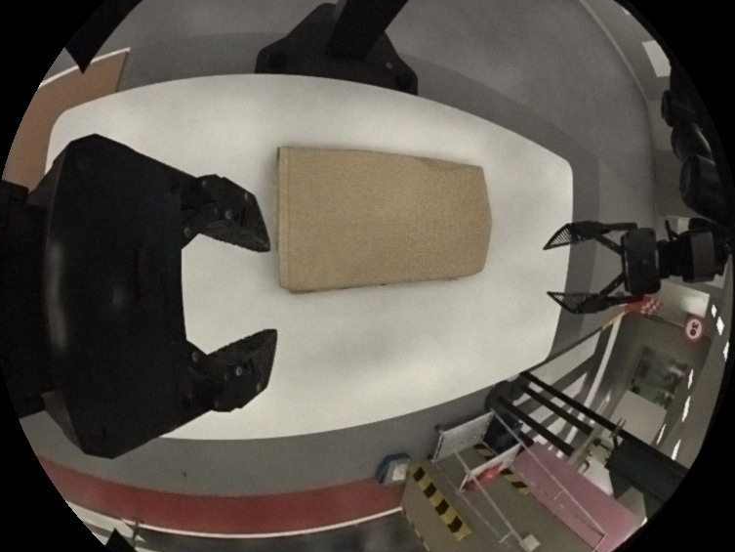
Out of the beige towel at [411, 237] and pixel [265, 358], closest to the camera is pixel [265, 358].
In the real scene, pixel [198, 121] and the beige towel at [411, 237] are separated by 14 inches, point to point.
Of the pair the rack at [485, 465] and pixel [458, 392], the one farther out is the rack at [485, 465].
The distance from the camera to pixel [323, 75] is 28 inches.
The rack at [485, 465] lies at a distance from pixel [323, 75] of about 92 inches.
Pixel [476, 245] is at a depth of 16 inches.
